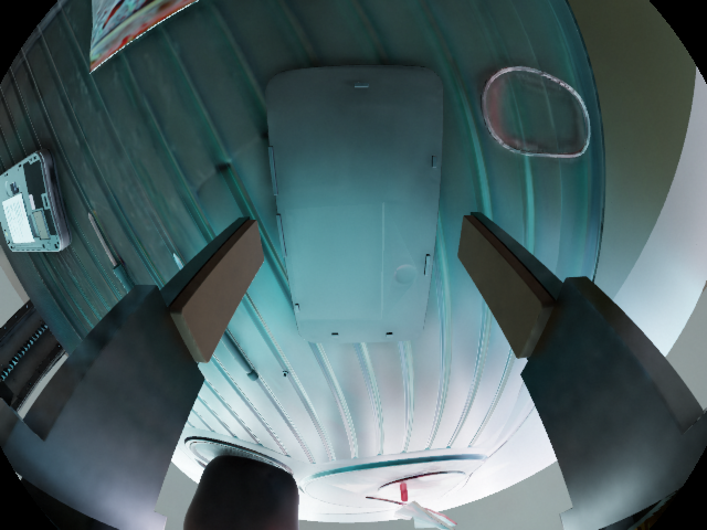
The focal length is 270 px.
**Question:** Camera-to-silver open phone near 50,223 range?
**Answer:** Maybe 8cm.

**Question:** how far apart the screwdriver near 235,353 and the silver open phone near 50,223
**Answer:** Somewhere around 13cm.

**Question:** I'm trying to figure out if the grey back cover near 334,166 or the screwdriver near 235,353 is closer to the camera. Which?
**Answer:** That would be the grey back cover.

